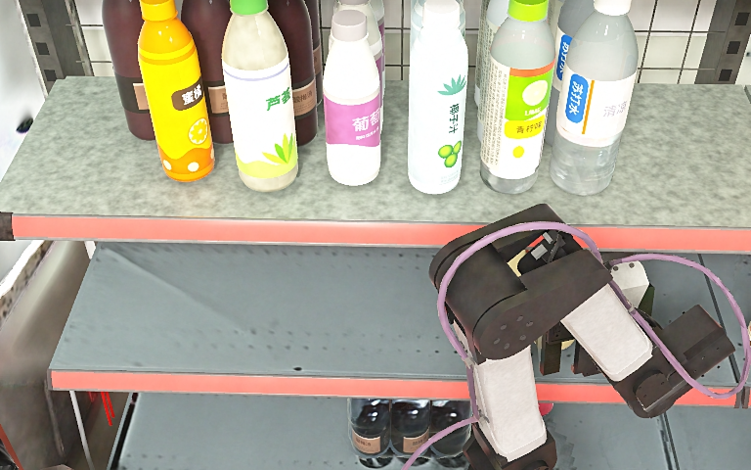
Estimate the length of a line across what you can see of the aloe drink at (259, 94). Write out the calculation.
Actual size ~ 6.9 cm
Edges: (227, 98), (292, 91)
Size in the image = sqrt((292 - 227)**2 + (98 - 91)**2) = 65 px
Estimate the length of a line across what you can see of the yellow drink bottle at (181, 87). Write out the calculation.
Actual size ~ 6.1 cm
Edges: (145, 94), (202, 84)
Size in the image = sqrt((202 - 145)**2 + (94 - 84)**2) = 58 px
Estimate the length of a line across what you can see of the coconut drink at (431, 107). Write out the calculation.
Actual size ~ 6.0 cm
Edges: (408, 106), (465, 109)
Size in the image = sqrt((465 - 408)**2 + (109 - 106)**2) = 57 px
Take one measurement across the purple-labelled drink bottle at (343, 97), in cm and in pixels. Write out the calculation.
Actual size ~ 6.0 cm
Edges: (323, 97), (380, 97)
Size in the image = 380 - 323 = 57 px
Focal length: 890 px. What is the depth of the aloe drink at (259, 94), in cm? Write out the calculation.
Depth = focal length * actual size / size in the image = 890 * 6.9 / 65 = 94.5 cm
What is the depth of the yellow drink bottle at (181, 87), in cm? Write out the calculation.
Depth = focal length * actual size / size in the image = 890 * 6.1 / 58 = 93.6 cm
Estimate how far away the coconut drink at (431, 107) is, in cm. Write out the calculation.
Depth = focal length * actual size / size in the image = 890 * 6.0 / 57 = 93.7 cm
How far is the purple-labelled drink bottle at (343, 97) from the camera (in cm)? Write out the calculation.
Depth = focal length * actual size / size in the image = 890 * 6.0 / 57 = 93.7 cm
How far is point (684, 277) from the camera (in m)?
1.283
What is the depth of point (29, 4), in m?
1.107
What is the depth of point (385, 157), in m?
1.052
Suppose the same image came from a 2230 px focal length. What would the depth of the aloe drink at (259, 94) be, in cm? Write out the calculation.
Depth = focal length * actual size / size in the image = 2230 * 6.9 / 65 = 236.7 cm
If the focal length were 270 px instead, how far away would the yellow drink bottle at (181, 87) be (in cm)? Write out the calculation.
Depth = focal length * actual size / size in the image = 270 * 6.1 / 58 = 28.4 cm
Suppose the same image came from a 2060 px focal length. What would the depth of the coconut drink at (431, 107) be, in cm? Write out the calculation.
Depth = focal length * actual size / size in the image = 2060 * 6.0 / 57 = 216.8 cm
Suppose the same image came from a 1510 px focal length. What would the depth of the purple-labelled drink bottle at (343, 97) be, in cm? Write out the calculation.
Depth = focal length * actual size / size in the image = 1510 * 6.0 / 57 = 158.9 cm
